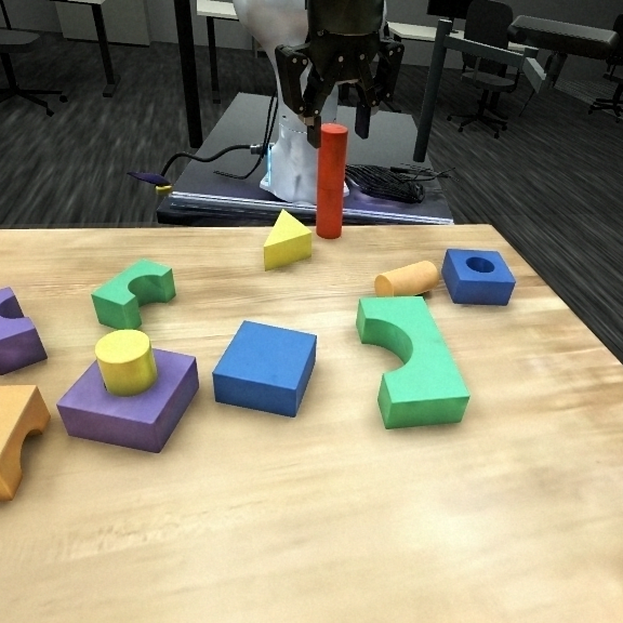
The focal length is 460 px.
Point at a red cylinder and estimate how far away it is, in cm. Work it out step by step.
Position in the image: (329, 170)
Edges: (326, 238), (334, 124)
Span in pixels = sqrt((334 - 326)**2 + (238 - 124)**2) = 114 px
Real span ~ 15.6 cm
Depth = focal length * real span / span in pixels = 460 * 15.6 / 114 = 62.9 cm
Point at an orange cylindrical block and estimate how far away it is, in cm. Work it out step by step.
Position in the image: (419, 279)
Edges: (375, 291), (437, 272)
Span in pixels = sqrt((437 - 375)**2 + (291 - 272)**2) = 65 px
Real span ~ 8.3 cm
Depth = focal length * real span / span in pixels = 460 * 8.3 / 65 = 58.7 cm
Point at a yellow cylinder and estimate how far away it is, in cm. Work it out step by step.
Position in the image: (123, 376)
Edges: (117, 331), (138, 394)
Span in pixels = sqrt((138 - 117)**2 + (394 - 331)**2) = 66 px
Real span ~ 5.3 cm
Depth = focal length * real span / span in pixels = 460 * 5.3 / 66 = 36.9 cm
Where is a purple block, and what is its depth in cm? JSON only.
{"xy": [135, 420], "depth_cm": 34.9}
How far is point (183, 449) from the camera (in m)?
0.378
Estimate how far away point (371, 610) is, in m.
0.305
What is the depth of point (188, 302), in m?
0.524
